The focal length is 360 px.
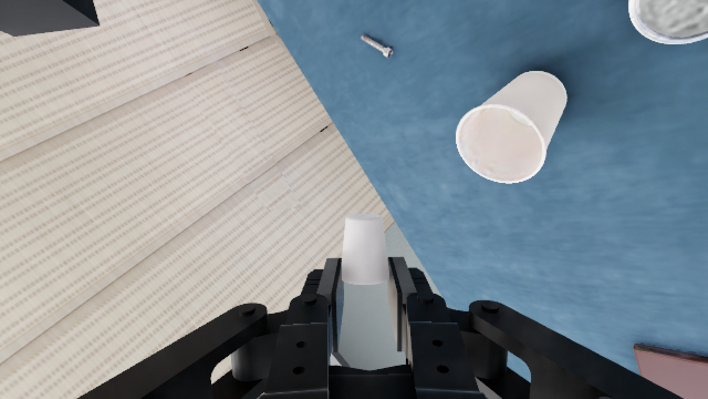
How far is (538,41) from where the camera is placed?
12.31 inches

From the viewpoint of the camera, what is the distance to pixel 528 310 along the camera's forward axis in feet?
1.79

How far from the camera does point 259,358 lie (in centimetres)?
10.6

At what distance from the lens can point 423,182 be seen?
51.9 cm

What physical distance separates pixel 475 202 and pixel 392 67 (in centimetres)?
20.4

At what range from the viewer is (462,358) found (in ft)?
0.25

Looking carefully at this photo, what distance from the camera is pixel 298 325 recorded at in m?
0.09

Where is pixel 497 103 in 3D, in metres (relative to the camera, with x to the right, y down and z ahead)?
(0.113, -0.075, 0.283)

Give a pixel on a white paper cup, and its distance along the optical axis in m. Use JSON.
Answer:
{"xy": [508, 126], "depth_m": 0.357}

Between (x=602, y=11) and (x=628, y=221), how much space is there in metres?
0.20

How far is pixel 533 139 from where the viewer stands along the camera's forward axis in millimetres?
341

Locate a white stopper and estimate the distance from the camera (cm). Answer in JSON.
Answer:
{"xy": [364, 268], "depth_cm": 14.2}

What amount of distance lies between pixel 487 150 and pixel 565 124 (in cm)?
7.8

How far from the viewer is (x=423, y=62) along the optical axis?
398mm

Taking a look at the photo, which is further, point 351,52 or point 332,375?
point 351,52

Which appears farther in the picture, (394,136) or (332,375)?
(394,136)

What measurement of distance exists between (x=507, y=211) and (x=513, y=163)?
0.462 feet

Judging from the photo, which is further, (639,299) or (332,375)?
(639,299)

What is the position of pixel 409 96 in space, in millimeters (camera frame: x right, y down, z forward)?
(68, -125, 439)
